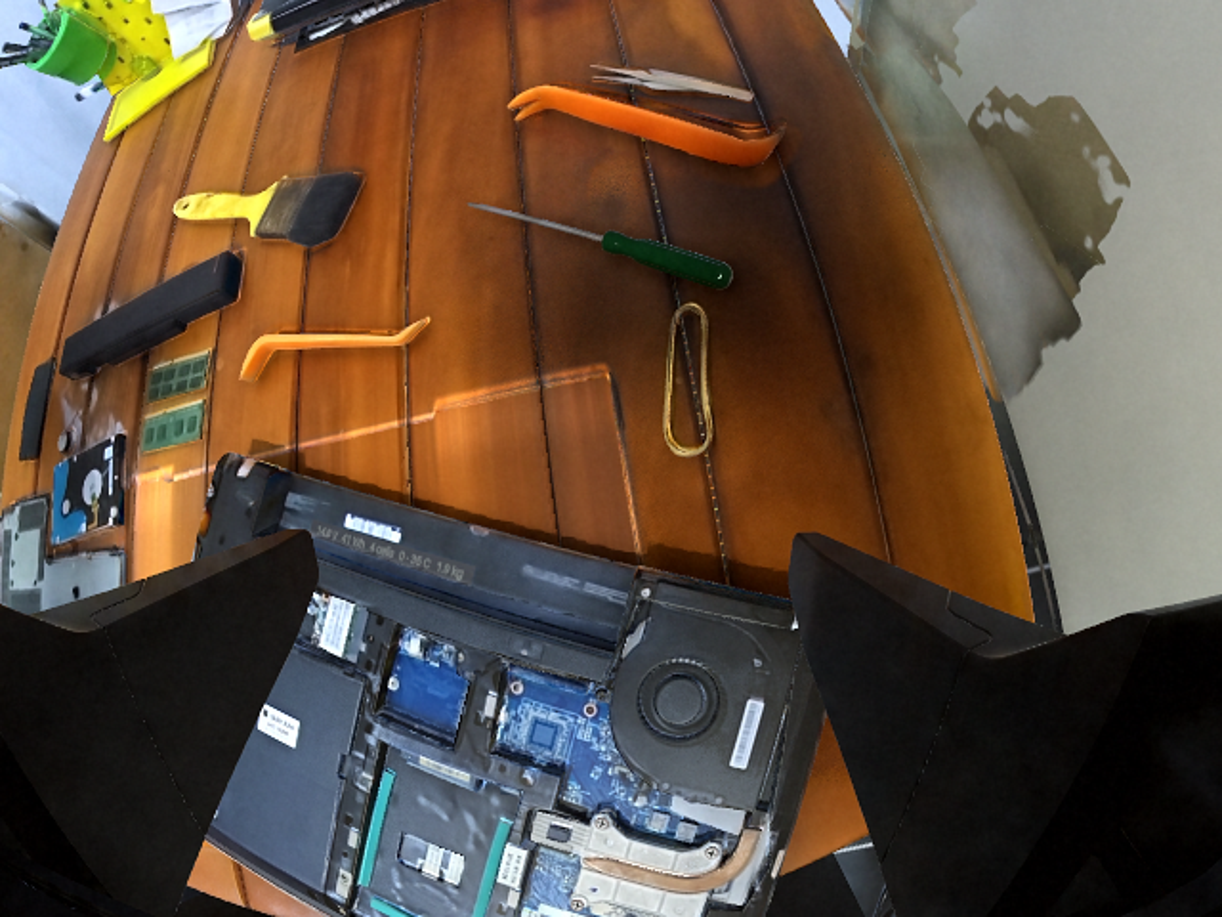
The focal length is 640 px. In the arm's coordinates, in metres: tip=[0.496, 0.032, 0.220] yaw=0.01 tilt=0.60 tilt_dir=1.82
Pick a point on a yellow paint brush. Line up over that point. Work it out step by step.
Yellow paint brush: pixel (302, 207)
Going straight down, the gripper lands at: (647, 596)
Offset right in the picture ≈ -0.240 m
Offset up in the picture ≈ 0.259 m
Picture right, in the arm's axes = (cos(yaw), sin(yaw)) = (cos(0.01), sin(0.01)) = (1.000, 0.010)
Picture up, in the arm's axes = (-sin(yaw), cos(yaw)) = (-0.010, 1.000)
Move = offset right * picture right + offset up * picture up = -0.240 * (1.000, 0.010) + 0.259 * (-0.010, 1.000) = (-0.243, 0.257) m
Goal = tip + move = (0.496, 0.032) + (-0.243, 0.257) = (0.253, 0.289) m
Distance to move = sqrt((-0.243)^2 + 0.257^2) = 0.354 m
Lined up before the move (within 0.02 m)? 0.354 >= 0.02, so no
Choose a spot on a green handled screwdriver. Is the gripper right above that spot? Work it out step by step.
Green handled screwdriver: pixel (669, 264)
Going straight down, the gripper lands at: (647, 596)
Offset right in the picture ≈ 0.013 m
Offset up in the picture ≈ 0.174 m
Picture right, in the arm's axes = (cos(yaw), sin(yaw)) = (cos(0.01), sin(0.01)) = (1.000, 0.010)
Picture up, in the arm's axes = (-sin(yaw), cos(yaw)) = (-0.010, 1.000)
Move = offset right * picture right + offset up * picture up = 0.013 * (1.000, 0.010) + 0.174 * (-0.010, 1.000) = (0.011, 0.174) m
Goal = tip + move = (0.496, 0.032) + (0.011, 0.174) = (0.507, 0.206) m
Distance to move = sqrt(0.011^2 + 0.174^2) = 0.174 m
Lined up (within 0.02 m)? 0.174 >= 0.02, so no
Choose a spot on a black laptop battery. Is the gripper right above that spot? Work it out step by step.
Black laptop battery: pixel (163, 316)
Going straight down, the gripper lands at: (647, 596)
Offset right in the picture ≈ -0.354 m
Offset up in the picture ≈ 0.188 m
Picture right, in the arm's axes = (cos(yaw), sin(yaw)) = (cos(0.01), sin(0.01)) = (1.000, 0.010)
Picture up, in the arm's axes = (-sin(yaw), cos(yaw)) = (-0.010, 1.000)
Move = offset right * picture right + offset up * picture up = -0.354 * (1.000, 0.010) + 0.188 * (-0.010, 1.000) = (-0.356, 0.184) m
Goal = tip + move = (0.496, 0.032) + (-0.356, 0.184) = (0.140, 0.216) m
Distance to move = sqrt((-0.356)^2 + 0.184^2) = 0.401 m
Lined up (within 0.02 m)? 0.401 >= 0.02, so no
